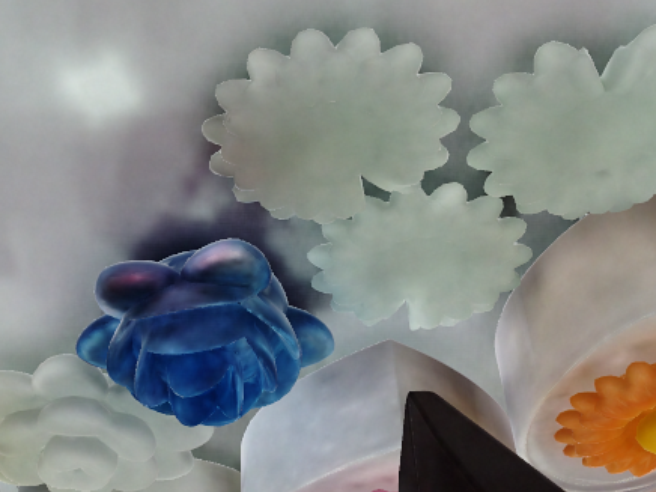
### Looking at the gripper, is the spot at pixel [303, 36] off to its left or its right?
Right.

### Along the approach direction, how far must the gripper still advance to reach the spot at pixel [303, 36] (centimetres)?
1.2 cm.

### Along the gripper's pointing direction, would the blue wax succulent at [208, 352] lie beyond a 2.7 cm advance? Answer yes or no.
No.

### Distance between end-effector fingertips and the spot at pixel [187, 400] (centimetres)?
1.5 cm.

